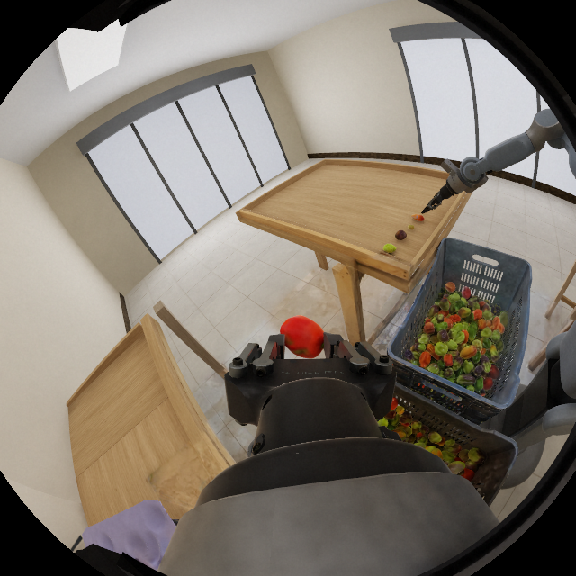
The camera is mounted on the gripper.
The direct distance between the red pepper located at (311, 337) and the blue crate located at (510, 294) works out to 1.00 meters.
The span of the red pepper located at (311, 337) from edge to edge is 0.04 meters.
